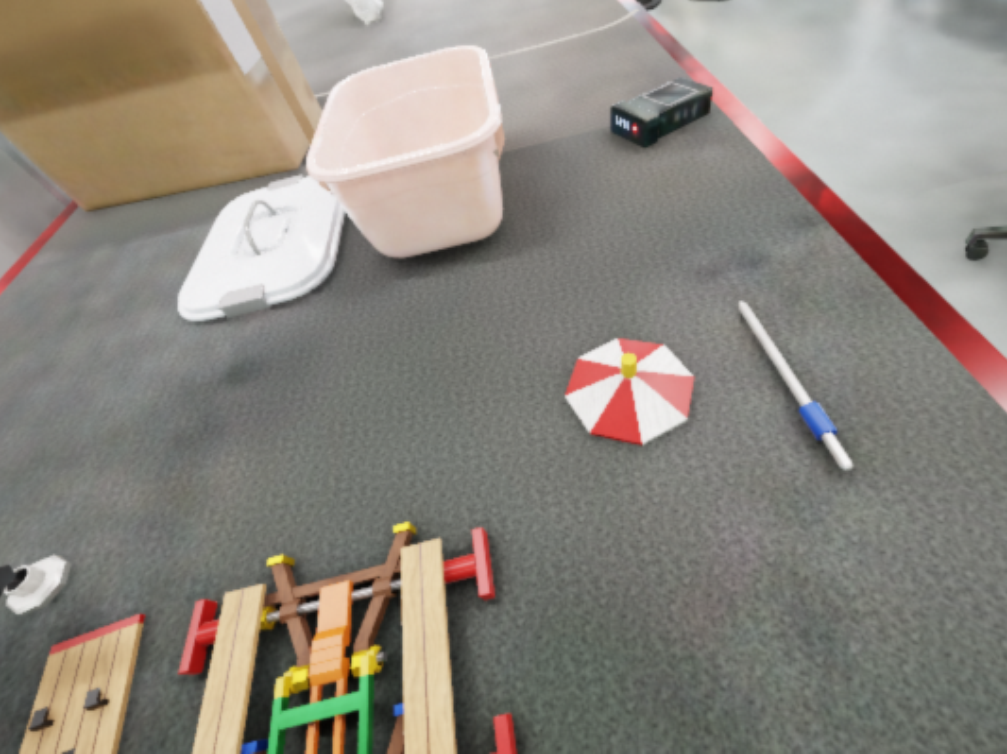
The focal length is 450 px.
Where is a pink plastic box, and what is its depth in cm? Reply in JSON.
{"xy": [397, 119], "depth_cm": 70.2}
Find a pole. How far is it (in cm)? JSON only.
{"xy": [820, 429], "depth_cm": 35.3}
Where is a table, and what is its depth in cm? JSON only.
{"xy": [78, 692], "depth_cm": 33.9}
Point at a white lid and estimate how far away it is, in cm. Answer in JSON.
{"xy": [273, 261], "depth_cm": 61.7}
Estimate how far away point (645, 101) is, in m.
0.675
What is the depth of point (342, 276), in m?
0.607
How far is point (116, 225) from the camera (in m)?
0.822
